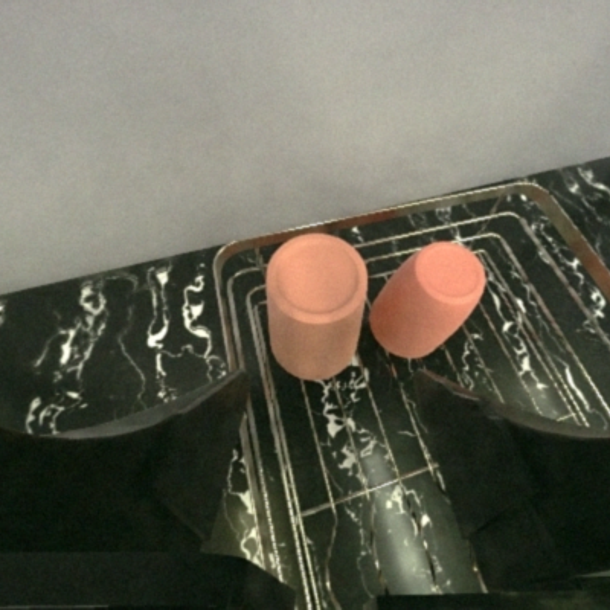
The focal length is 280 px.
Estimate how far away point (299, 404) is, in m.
0.288
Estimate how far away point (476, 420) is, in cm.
8.7
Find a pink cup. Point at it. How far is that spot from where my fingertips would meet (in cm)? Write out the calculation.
Where the fingertips would meet: at (331, 368), depth: about 13.9 cm
Pink cup: at (313, 299), depth: about 16.3 cm
Forward = object depth - fingertip depth = 16.3 - 13.9 = 2.4 cm
Right of the fingertips: about -1.1 cm
Down from the fingertips: about -3.3 cm
Distance = sqrt(forward^2 + right^2 + down^2) = sqrt(2.4^2 + (-1.1)^2 + (-3.3)^2) = 4.2 cm
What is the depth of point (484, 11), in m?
0.234
